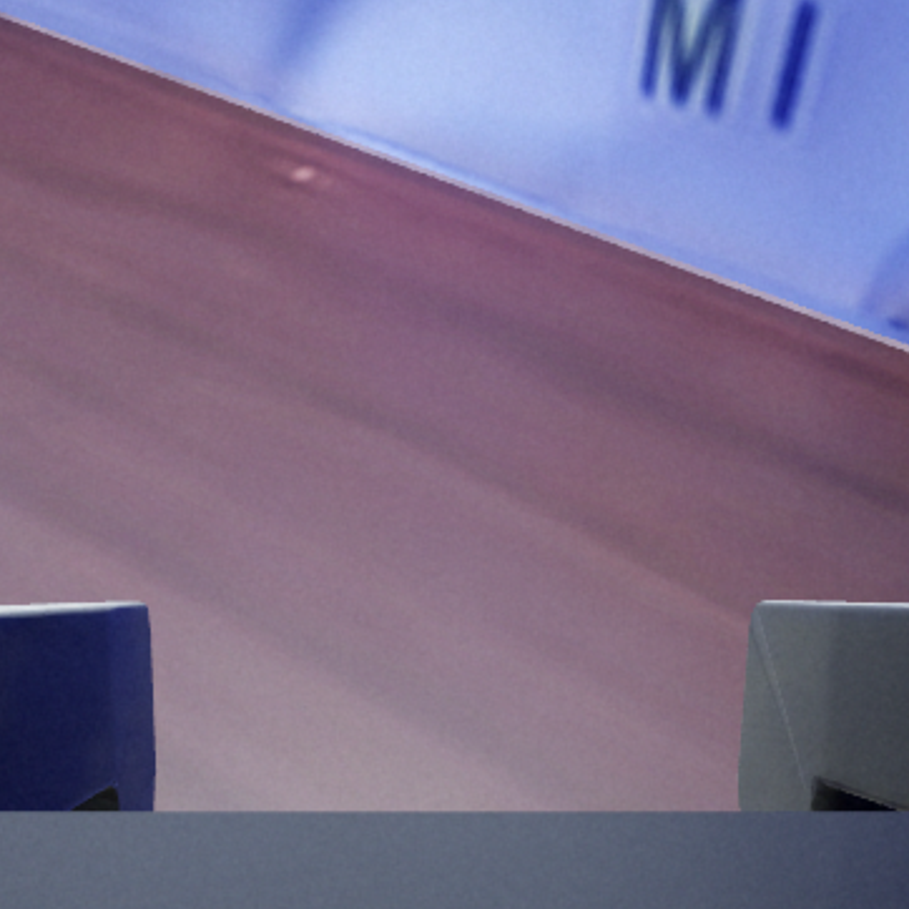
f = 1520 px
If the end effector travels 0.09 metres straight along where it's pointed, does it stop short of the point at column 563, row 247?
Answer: yep
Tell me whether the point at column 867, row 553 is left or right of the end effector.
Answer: right
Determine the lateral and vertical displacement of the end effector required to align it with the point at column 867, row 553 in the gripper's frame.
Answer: 0.080 metres right, 0.044 metres down
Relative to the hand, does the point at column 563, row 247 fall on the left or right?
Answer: right
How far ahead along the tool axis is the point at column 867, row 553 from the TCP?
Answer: approx. 0.147 metres
